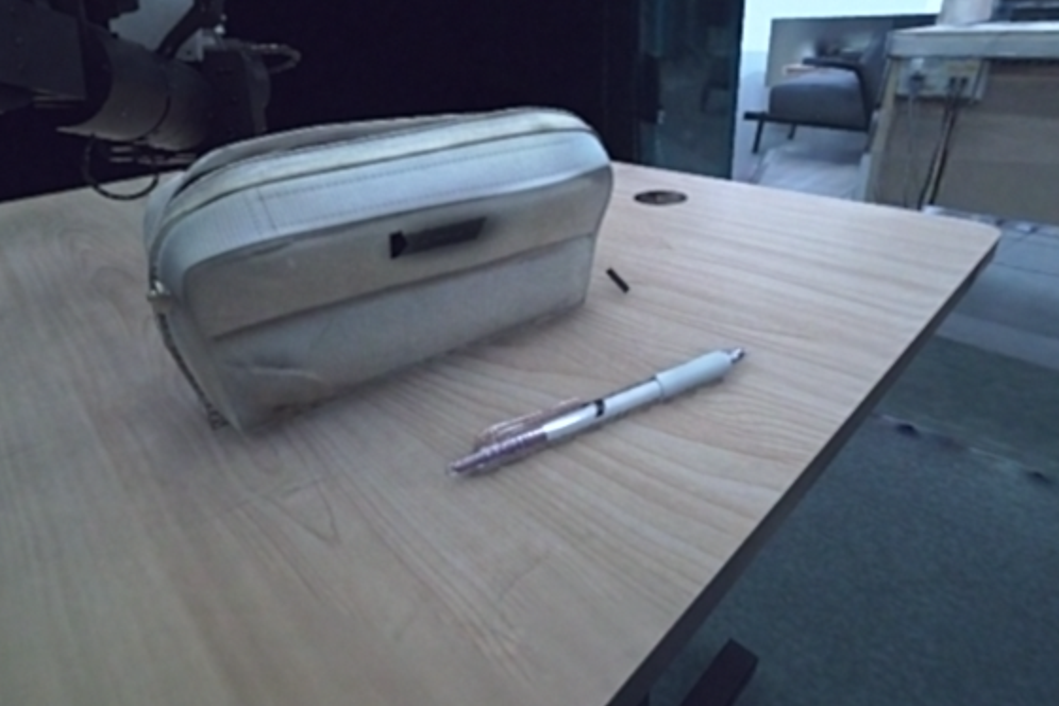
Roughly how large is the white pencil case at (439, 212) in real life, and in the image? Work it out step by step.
Real size ≈ 19.5 cm
Opposite edges: (154, 323), (603, 149)
Size in pixels = √((603 - 154)² + (323 - 149)²) = 482 px
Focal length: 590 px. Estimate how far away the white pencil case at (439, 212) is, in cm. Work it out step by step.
Depth = focal length × real size / size in pixels = 590 × 19.5 / 482 = 23.9 cm
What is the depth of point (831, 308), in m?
0.330
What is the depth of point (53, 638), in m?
0.169
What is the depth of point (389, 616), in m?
0.171
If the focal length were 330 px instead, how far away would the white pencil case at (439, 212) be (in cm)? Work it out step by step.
Depth = focal length × real size / size in pixels = 330 × 19.5 / 482 = 13.4 cm
